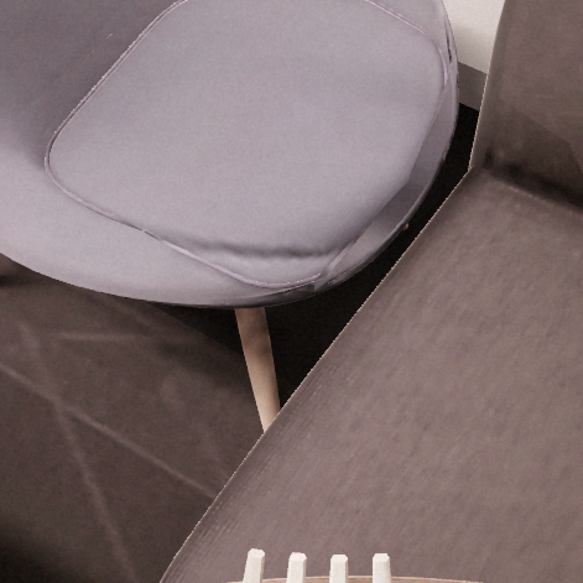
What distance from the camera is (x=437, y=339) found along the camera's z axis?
3.871 feet

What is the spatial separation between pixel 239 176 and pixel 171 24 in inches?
13.32

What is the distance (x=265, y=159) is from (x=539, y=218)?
338 millimetres

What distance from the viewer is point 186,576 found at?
104.3 centimetres

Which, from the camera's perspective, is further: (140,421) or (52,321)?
(52,321)

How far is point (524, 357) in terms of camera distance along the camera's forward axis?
116.9 centimetres

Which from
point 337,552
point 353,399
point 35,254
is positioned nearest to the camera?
point 337,552

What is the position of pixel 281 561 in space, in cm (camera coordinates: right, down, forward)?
(-0.9, 25.7, 104.1)

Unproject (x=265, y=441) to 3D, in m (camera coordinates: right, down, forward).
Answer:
(-0.027, 0.154, 1.123)

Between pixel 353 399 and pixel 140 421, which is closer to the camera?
pixel 353 399

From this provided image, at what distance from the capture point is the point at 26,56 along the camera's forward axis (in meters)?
1.442

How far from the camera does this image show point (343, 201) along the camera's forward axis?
1.329m

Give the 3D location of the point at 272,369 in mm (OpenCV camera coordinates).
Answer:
(-25, 106, 1479)

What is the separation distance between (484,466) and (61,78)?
779 millimetres

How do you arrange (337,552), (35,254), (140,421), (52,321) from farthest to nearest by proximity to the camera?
(52,321) → (140,421) → (35,254) → (337,552)

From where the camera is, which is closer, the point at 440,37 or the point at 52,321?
the point at 440,37

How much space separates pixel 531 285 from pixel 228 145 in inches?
15.95

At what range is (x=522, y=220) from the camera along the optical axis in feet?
4.269

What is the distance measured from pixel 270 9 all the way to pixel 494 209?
436 millimetres

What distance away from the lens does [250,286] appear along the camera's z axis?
48.88 inches

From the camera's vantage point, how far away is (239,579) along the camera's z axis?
1.033 m

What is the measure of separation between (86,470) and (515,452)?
0.699 m

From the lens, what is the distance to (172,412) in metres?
1.607
